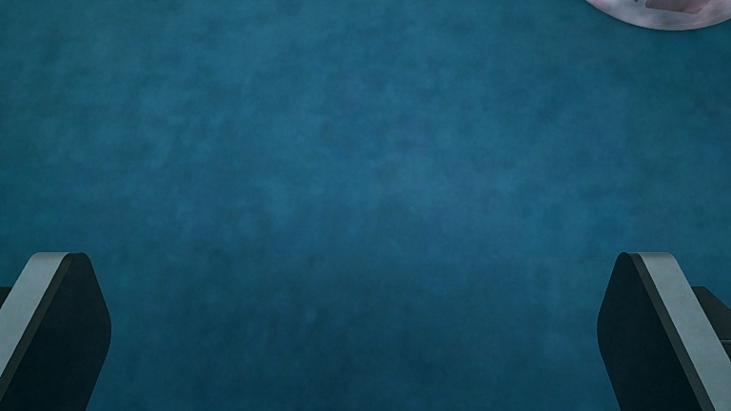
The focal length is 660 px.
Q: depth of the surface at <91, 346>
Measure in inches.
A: Close to 4.2 in.
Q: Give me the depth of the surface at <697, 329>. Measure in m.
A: 0.089 m, roughly.
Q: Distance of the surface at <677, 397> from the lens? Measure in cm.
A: It's roughly 8.6 cm from the lens.
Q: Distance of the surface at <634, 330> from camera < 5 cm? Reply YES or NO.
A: NO
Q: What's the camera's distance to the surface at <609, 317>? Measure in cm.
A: Looks like 10.9 cm.
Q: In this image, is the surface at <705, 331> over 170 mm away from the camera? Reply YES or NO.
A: NO
